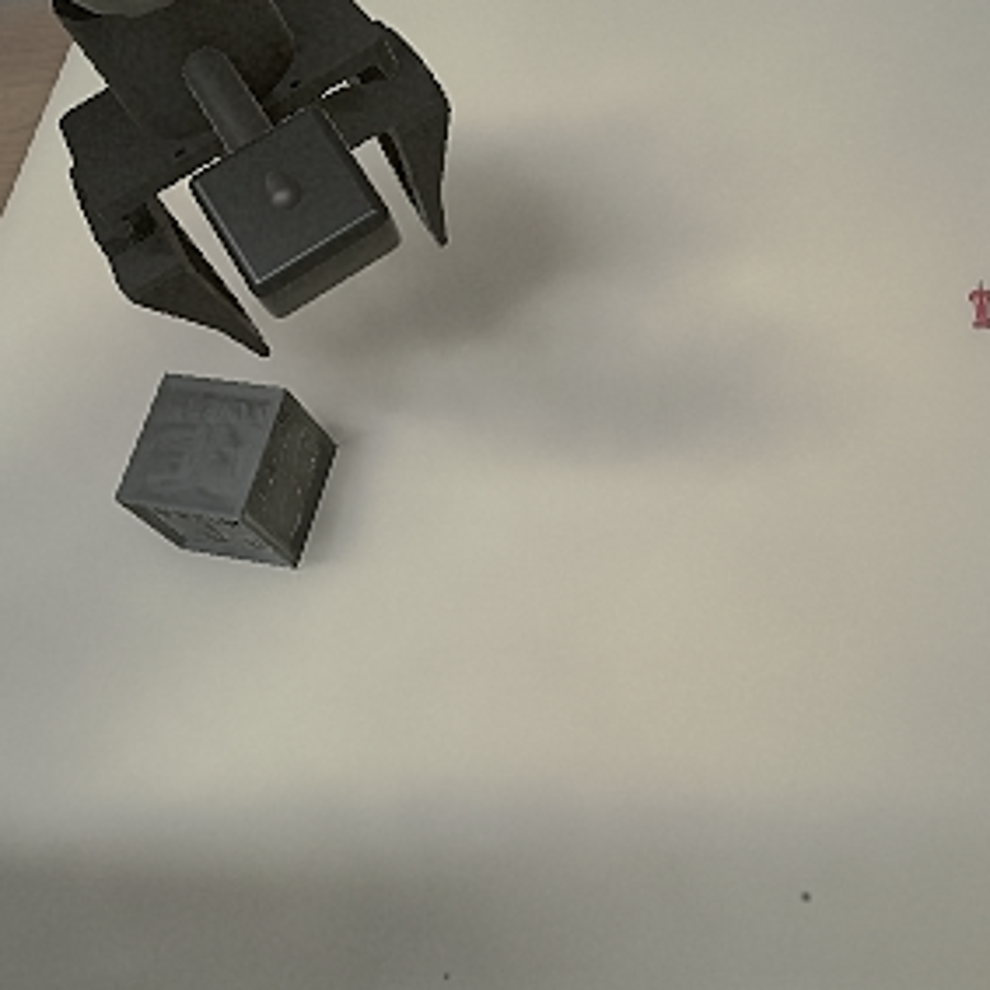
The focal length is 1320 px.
- Estimate the dark grey block at pixel x=264, y=449's real width, not how big it looks in the image. Measure in cm. Answer in a sentence.
- From the image, the width of the dark grey block at pixel x=264, y=449 is estimated at 7.4 cm.
